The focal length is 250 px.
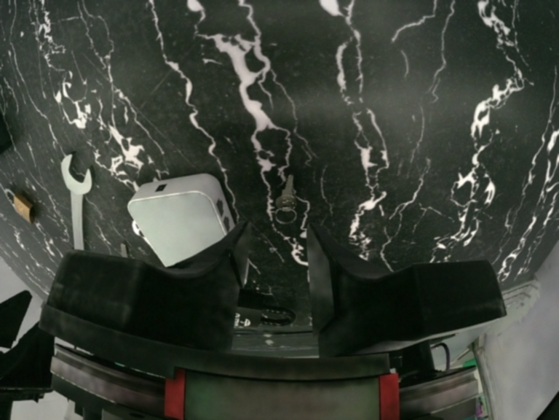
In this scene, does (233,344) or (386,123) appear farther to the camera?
(233,344)

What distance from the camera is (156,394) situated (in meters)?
0.028

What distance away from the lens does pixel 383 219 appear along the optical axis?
18.3cm

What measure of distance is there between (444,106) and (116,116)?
214mm

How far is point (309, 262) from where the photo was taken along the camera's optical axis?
13.7 cm

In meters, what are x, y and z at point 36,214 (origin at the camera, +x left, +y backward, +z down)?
(0.304, -0.203, 0.006)

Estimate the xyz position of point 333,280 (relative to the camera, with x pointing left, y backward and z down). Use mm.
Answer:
(-19, -83, 25)

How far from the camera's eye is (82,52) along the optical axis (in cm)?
10.3

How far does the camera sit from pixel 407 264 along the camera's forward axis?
220mm

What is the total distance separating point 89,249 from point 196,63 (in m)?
0.249

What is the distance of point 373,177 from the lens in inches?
6.30

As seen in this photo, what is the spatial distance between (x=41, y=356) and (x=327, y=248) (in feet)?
0.948

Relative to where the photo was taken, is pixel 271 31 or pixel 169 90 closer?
pixel 271 31

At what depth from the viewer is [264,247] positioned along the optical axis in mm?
209

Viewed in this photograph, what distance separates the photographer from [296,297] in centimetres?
26.2

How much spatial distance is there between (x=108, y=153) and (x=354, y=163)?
0.178 meters

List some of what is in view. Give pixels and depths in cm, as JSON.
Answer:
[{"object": "brass padlock", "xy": [25, 208], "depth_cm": 18.0}, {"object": "black padlock", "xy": [245, 303], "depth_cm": 24.1}, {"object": "silver wrench", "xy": [80, 186], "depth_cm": 16.5}, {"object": "small silver key", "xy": [285, 199], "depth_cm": 17.2}]

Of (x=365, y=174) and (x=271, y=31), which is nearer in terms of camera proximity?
(x=271, y=31)
